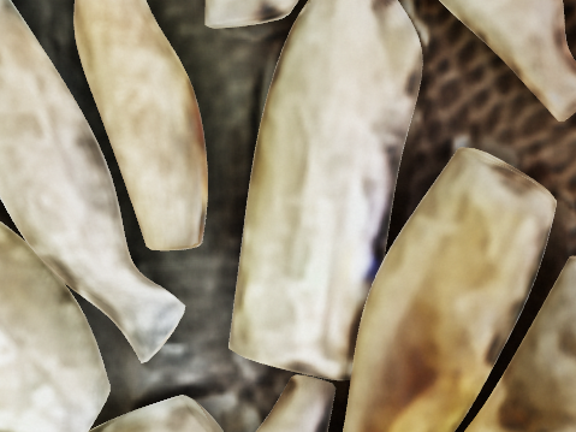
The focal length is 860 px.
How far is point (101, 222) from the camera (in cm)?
20.7
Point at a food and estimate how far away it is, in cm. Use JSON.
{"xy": [318, 175], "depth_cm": 20.5}
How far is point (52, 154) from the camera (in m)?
0.204
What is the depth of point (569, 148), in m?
0.204
